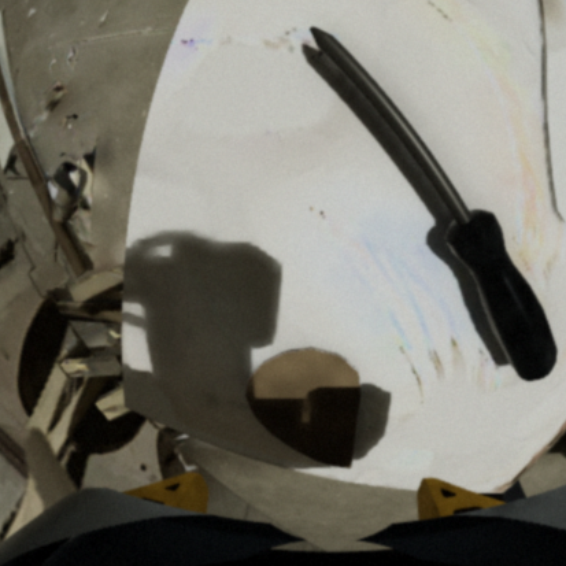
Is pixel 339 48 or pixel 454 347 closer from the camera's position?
pixel 339 48

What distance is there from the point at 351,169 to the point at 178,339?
0.359 feet

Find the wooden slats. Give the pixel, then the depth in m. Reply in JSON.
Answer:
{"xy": [92, 285], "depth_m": 0.432}

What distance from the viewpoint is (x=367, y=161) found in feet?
0.340

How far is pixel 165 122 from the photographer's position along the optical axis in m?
0.108

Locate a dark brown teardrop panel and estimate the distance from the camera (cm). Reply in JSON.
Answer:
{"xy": [306, 383], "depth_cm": 14.1}

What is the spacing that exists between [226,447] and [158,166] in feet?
0.525

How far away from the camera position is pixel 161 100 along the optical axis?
105 mm

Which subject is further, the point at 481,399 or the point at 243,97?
the point at 481,399

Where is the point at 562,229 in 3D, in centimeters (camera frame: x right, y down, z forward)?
(12.3, -2.6, 9.7)

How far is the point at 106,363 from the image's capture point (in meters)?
0.480

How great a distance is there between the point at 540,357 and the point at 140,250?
7.14 inches

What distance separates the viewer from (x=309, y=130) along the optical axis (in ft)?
0.338

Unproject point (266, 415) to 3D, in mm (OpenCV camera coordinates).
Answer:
(-10, 69, 153)

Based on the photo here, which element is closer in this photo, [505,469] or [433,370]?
[433,370]

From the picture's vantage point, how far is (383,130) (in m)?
0.099

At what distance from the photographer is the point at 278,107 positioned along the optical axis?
0.101 metres

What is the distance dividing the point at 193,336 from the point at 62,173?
17.64 inches

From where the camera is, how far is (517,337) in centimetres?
9.7

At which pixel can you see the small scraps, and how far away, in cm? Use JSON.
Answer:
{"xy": [65, 196], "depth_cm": 42.5}

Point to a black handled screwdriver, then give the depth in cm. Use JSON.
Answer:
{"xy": [483, 258], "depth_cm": 9.0}
